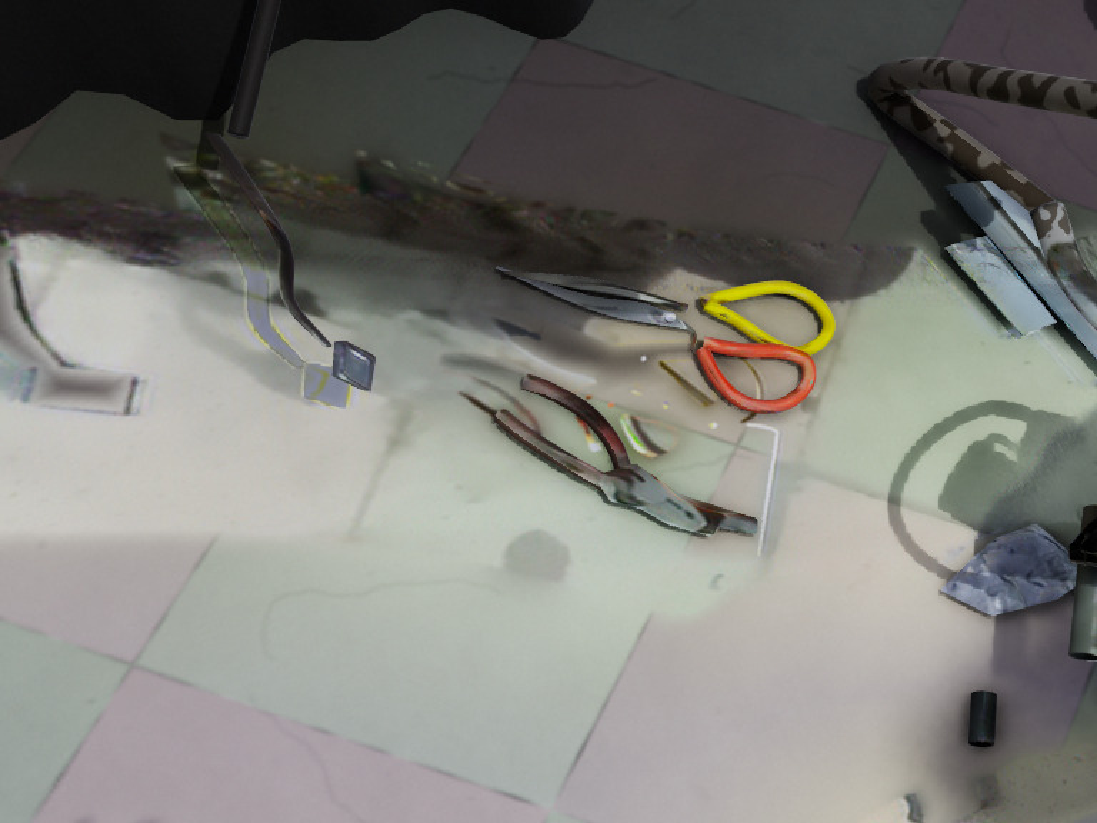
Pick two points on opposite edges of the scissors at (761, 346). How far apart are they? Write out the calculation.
Physical size ≈ 9.0 cm
Edge pixels: (702, 342), (819, 351)
Apparent size = √((819 − 702)² + (351 − 342)²) = 117 px
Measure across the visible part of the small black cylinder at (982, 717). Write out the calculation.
Physical size ≈ 4.0 cm
Edge pixels: (981, 747), (984, 690)
Apparent size = √((984 − 981)² + (747 − 690)²) = 57 px
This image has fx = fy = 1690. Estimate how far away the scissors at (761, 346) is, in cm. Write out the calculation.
Depth = focal length × physical size / apparent size = 1690 × 9.0 / 117 = 130.0 cm
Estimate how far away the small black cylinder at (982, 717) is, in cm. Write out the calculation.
Depth = focal length × physical size / apparent size = 1690 × 4.0 / 57 = 118.6 cm
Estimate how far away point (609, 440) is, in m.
1.236
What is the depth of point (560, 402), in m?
1.248
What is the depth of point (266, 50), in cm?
122.0
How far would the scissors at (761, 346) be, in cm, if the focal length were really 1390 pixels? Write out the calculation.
Depth = focal length × physical size / apparent size = 1390 × 9.0 / 117 = 106.9 cm
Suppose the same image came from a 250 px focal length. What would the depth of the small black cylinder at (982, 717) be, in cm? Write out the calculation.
Depth = focal length × physical size / apparent size = 250 × 4.0 / 57 = 17.5 cm
